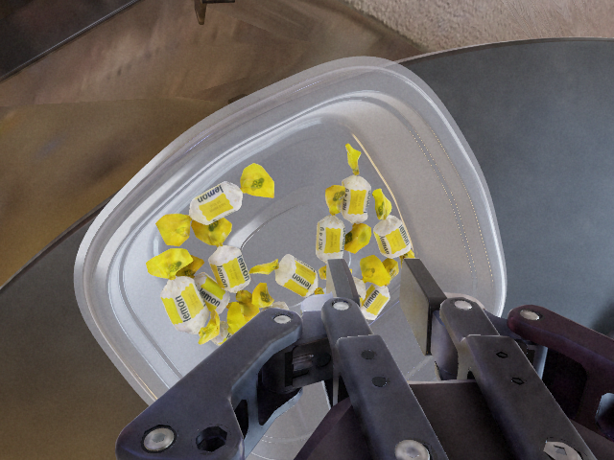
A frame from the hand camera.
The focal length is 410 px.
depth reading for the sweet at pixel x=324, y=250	21.7 centimeters
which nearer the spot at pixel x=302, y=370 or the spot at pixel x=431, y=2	The spot at pixel x=302, y=370
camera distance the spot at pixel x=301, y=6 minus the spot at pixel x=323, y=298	72.9 centimeters
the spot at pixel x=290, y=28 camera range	87.6 centimeters
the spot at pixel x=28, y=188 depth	84.7 centimeters
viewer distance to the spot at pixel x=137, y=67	82.7 centimeters
